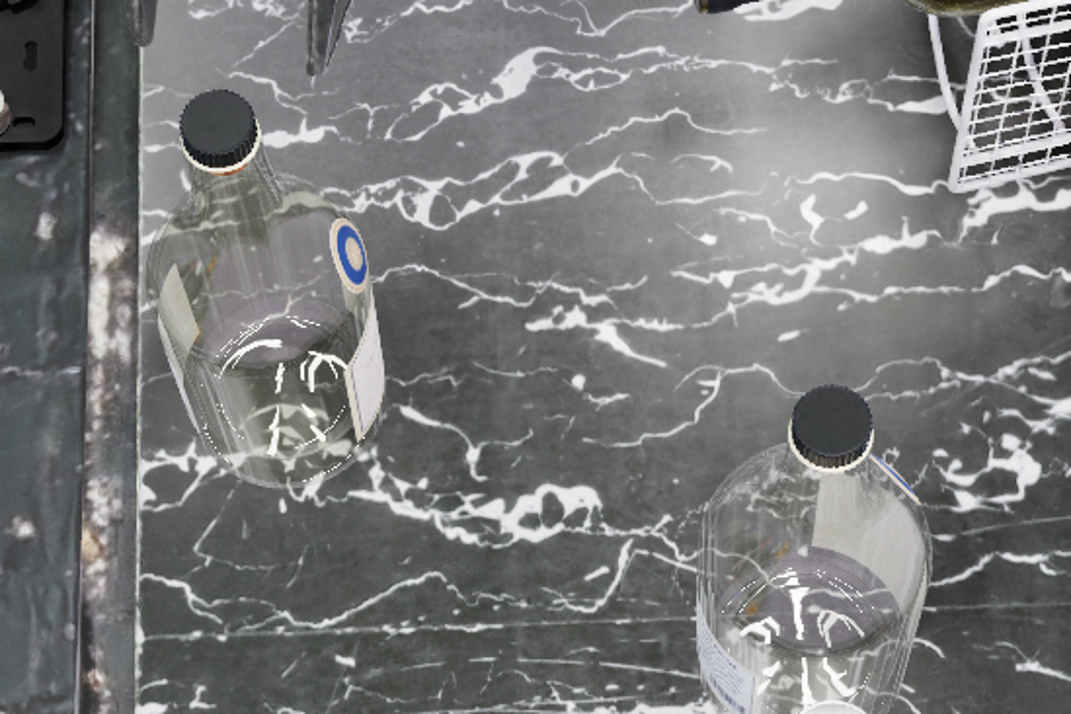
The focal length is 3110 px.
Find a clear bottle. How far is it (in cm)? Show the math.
Pixel: (291, 369)
Edges: (161, 340), (369, 275)
Span in pixels = sqrt((369 - 161)^2 + (340 - 275)^2) = 218 px
Actual span: about 8.8 cm
Depth = focal length * actual span / span in pixels = 3110 * 8.8 / 218 = 125.5 cm
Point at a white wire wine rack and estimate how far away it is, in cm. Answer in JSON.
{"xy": [980, 41], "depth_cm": 128.5}
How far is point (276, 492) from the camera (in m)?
1.368
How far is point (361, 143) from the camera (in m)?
1.433
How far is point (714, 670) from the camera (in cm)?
126.4
